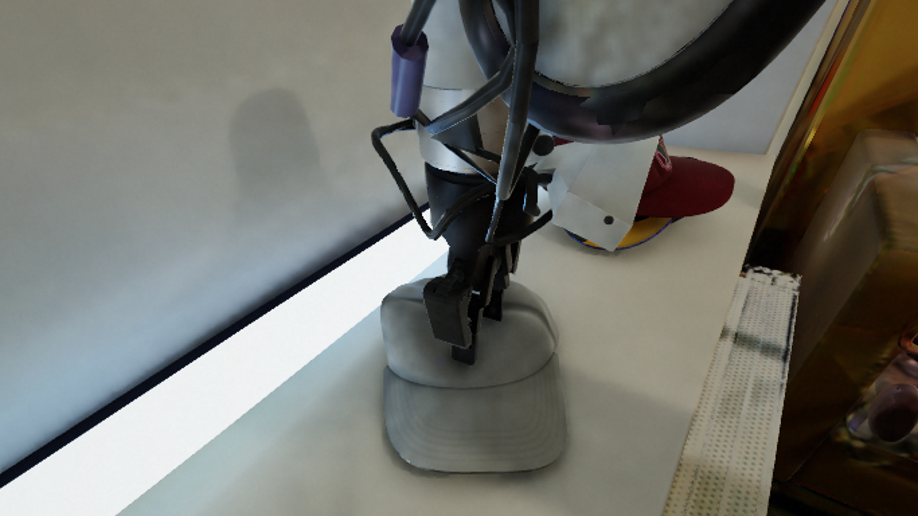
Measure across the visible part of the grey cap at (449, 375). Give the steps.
Real span ≈ 17.5 cm
Endpoints: (383, 378), (560, 372)
Apparent span = √((560 − 383)² + (378 − 372)²) = 177 px
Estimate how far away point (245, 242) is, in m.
0.399
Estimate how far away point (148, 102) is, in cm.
29.5
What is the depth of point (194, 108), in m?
0.319
